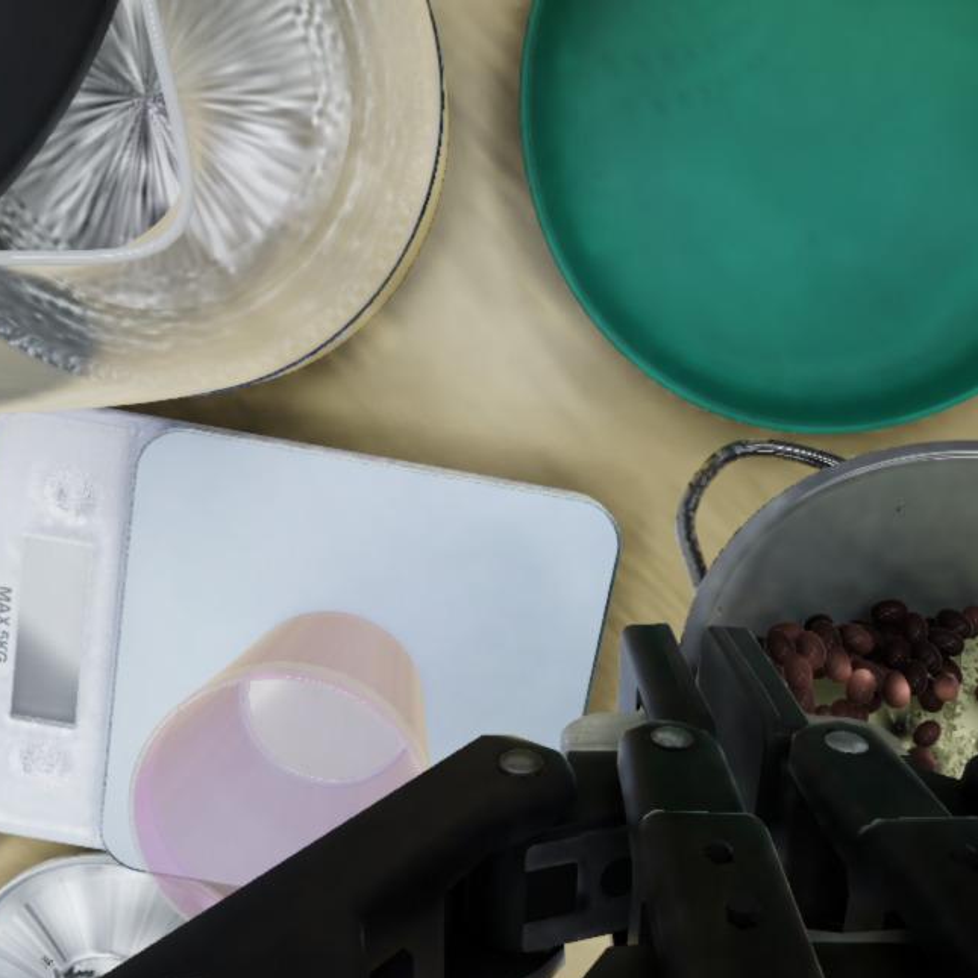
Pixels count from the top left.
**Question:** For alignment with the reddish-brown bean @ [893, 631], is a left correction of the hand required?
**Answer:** no

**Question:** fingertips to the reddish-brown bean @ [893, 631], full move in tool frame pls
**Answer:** right: 5.2 centimetres, down: 1.0 centimetres, forward: 4.7 centimetres

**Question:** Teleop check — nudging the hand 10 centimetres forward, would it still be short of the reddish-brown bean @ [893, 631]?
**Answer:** no

